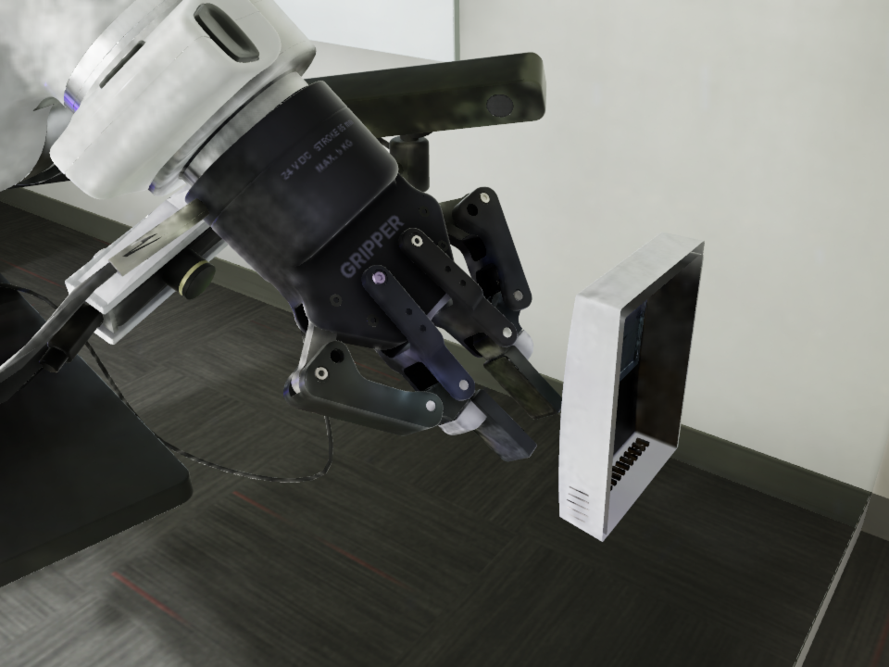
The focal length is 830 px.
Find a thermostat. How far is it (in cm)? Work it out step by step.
Location: (657, 283)
Endpoints: (603, 540), (643, 244)
Size in pixels = sqrt((643 - 603)^2 + (540 - 244)^2) = 299 px
True size: about 13.2 cm
Depth = focal length * true size / size in pixels = 830 * 13.2 / 299 = 36.6 cm
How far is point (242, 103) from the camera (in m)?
0.305
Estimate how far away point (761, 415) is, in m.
1.867
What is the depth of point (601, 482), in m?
0.351
